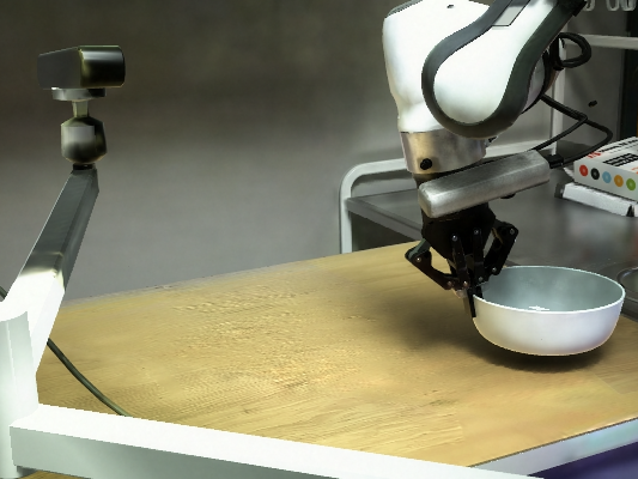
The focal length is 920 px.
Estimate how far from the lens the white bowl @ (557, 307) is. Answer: approx. 1.13 m
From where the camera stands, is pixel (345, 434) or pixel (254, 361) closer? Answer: pixel (345, 434)
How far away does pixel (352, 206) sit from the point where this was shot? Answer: approx. 1.86 m
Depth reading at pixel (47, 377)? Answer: approx. 1.05 m
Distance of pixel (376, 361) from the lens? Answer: approx. 1.07 m
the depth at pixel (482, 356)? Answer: approx. 1.07 m
